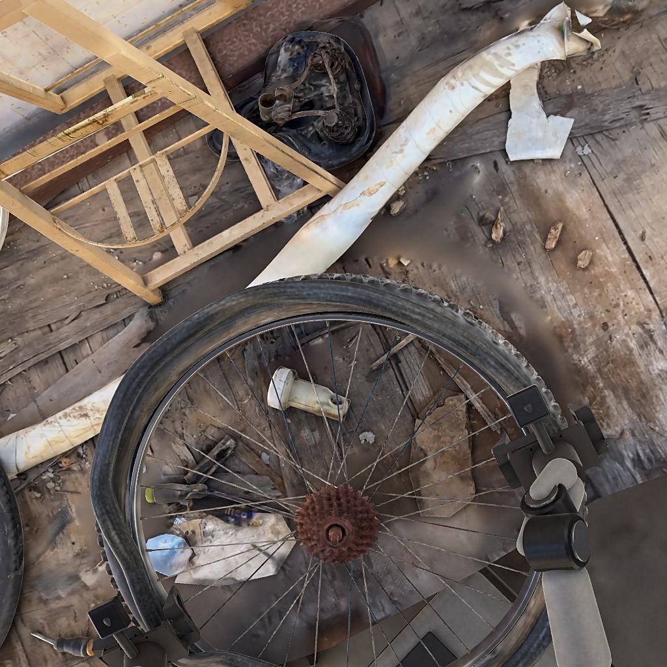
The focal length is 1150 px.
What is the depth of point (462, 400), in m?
1.644
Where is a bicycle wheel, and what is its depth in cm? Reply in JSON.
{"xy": [344, 521], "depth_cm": 152.5}
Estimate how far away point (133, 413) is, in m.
1.546
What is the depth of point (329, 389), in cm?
170.9
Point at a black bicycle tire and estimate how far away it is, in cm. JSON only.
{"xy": [113, 518], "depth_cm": 157.0}
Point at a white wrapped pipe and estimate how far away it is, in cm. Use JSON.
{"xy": [512, 53], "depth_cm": 156.0}
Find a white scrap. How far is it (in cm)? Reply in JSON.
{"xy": [524, 142], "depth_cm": 166.9}
